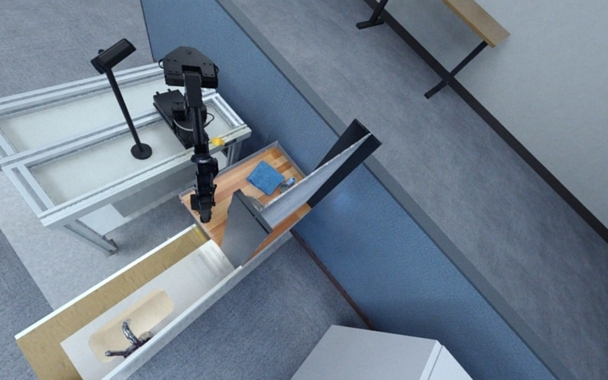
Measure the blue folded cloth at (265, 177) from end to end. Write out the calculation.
True size: about 10.5 cm
Edge pixels: (254, 169), (277, 186)
Size in pixels = sqrt((277 - 254)^2 + (186 - 169)^2) = 29 px
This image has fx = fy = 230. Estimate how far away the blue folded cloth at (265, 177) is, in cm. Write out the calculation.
Depth = focal length * true size / size in pixels = 230 * 10.5 / 29 = 83.3 cm
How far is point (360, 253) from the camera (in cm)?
103.1
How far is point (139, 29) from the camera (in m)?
1.658
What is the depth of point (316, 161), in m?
0.917
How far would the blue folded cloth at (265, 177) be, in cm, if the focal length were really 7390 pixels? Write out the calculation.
Depth = focal length * true size / size in pixels = 7390 * 10.5 / 29 = 2675.7 cm
